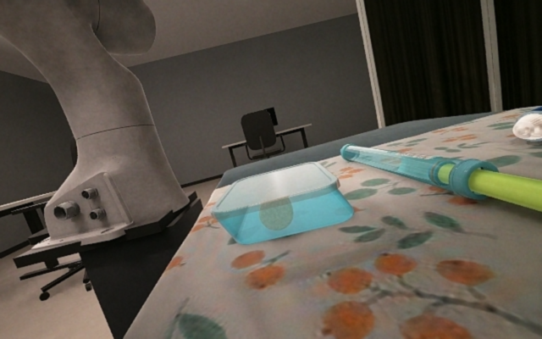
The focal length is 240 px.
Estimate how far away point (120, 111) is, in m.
0.335
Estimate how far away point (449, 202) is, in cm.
18.7
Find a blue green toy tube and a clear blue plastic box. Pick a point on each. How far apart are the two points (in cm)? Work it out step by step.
Blue green toy tube: at (482, 179), depth ~ 16.3 cm
Clear blue plastic box: at (298, 217), depth ~ 19.5 cm
Gap in the image plane ~ 12.8 cm
Depth gap = 19.5 - 16.3 = 3.2 cm
Straight-line distance = sqrt(gap in the image plane**2 + depth gap**2) = sqrt(12.8**2 + 3.2**2) = 13.2 cm
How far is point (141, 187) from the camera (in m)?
0.341
